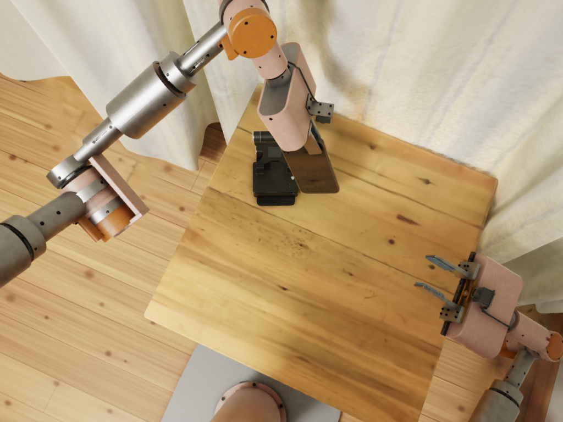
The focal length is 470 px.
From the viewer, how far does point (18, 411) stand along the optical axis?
1413 mm

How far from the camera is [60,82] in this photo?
5.523ft

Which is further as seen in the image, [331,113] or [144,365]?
[144,365]

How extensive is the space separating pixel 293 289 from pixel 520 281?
1.355 ft

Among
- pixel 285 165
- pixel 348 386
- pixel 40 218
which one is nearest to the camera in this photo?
pixel 40 218

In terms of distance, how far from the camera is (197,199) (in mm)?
1578

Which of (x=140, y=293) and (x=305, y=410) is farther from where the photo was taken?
(x=140, y=293)

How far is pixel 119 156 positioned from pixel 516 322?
131.5cm

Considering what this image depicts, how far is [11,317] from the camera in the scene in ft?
4.857

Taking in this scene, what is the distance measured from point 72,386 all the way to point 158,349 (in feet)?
0.894

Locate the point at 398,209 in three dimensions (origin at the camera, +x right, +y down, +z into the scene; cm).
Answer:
(24.8, -0.4, 99.8)

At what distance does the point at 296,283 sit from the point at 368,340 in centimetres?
17.9

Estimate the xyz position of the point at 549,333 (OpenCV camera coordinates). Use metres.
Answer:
(0.450, 0.206, 0.794)

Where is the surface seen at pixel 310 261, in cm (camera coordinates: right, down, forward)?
(5.9, 10.3, 97.0)

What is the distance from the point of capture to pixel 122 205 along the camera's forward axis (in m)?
0.666

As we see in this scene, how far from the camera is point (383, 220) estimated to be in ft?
3.254

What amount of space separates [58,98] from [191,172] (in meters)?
0.557

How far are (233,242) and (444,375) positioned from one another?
0.873 metres

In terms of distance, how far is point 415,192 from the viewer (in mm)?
1007

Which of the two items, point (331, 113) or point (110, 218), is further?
point (331, 113)

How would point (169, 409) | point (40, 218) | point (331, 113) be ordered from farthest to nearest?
point (169, 409) → point (331, 113) → point (40, 218)

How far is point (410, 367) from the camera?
0.919 meters

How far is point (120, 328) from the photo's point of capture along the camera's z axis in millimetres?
1473
